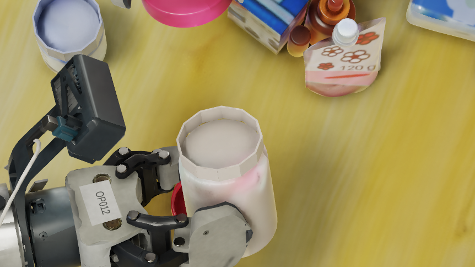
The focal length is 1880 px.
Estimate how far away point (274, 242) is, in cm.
147.9
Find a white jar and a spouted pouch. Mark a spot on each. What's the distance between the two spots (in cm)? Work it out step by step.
White jar: at (209, 167), depth ≈ 125.0 cm
Spouted pouch: at (333, 73), depth ≈ 145.6 cm
Difference across the image ≈ 10.4 cm
Depth difference = 145.6 − 125.0 = 20.6 cm
Total distance = √(difference across the image² + depth difference²) = √(10.4² + 20.6²) = 23.1 cm
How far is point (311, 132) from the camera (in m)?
1.50
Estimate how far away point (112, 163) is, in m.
1.32
